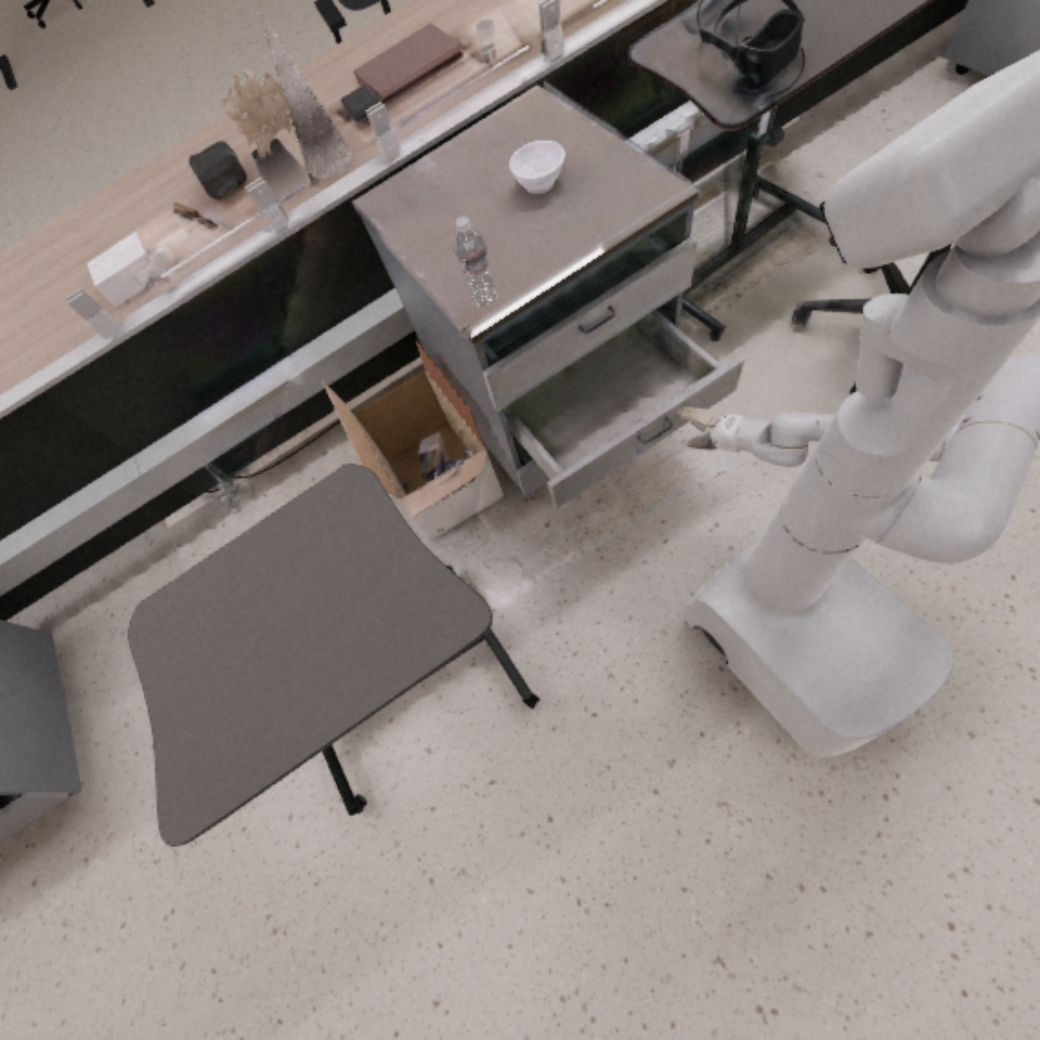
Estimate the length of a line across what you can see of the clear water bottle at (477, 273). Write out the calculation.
Actual size ≈ 19.3 cm
Endpoints: (459, 217), (488, 304)
Size in the image = √((488 - 459)² + (304 - 217)²) = 92 px
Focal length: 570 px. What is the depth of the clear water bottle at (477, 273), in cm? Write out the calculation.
Depth = focal length × actual size / size in the image = 570 × 19.3 / 92 = 119.6 cm
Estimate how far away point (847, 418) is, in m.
0.849
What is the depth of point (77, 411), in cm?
175.1
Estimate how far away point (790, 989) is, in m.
1.338
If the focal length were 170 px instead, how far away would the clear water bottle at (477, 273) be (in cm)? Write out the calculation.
Depth = focal length × actual size / size in the image = 170 × 19.3 / 92 = 35.7 cm
